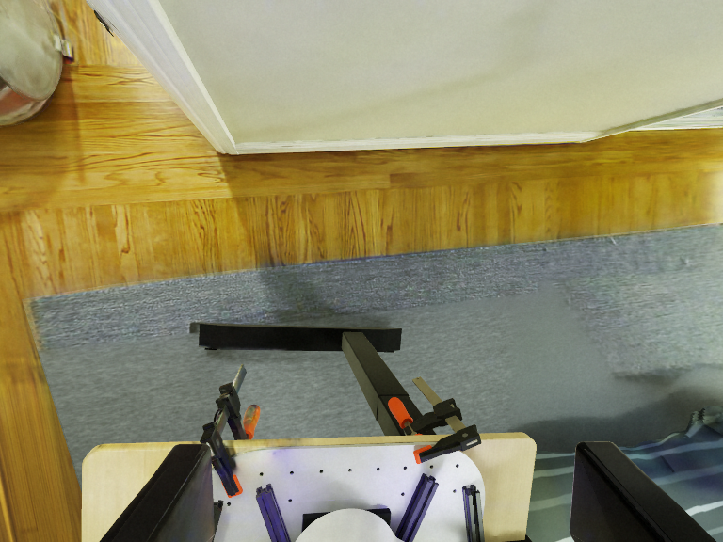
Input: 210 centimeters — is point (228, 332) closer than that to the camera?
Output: Yes.
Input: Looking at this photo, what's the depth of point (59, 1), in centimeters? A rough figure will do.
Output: 119
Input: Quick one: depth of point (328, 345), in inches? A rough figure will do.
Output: 54
